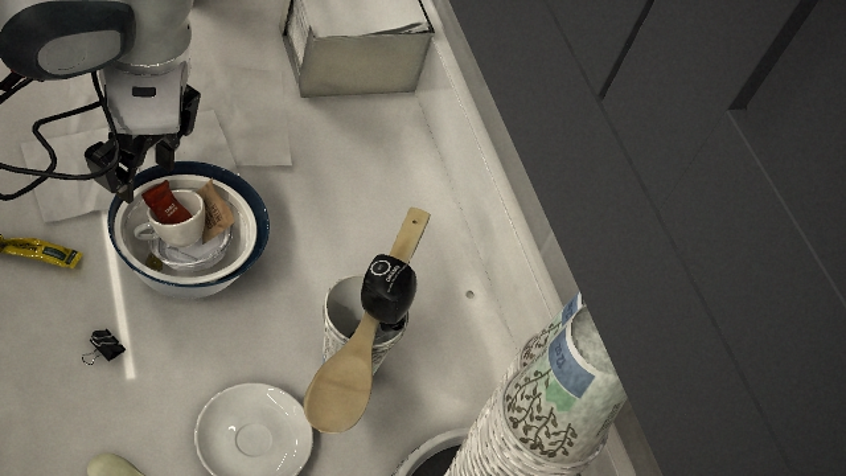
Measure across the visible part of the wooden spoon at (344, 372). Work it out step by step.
Real size ≈ 5.2 cm
Edges: (327, 361), (371, 390)
Size in the image = √((371 - 327)² + (390 - 361)²) = 53 px
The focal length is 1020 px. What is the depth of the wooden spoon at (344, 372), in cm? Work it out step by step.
Distance = focal length × real size / size in the image = 1020 × 5.2 / 53 = 100.1 cm
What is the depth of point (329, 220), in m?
1.267
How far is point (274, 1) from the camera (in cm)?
148.2
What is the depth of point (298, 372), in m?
1.131
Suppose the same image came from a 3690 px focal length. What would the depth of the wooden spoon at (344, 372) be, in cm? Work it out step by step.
Distance = focal length × real size / size in the image = 3690 × 5.2 / 53 = 362.0 cm
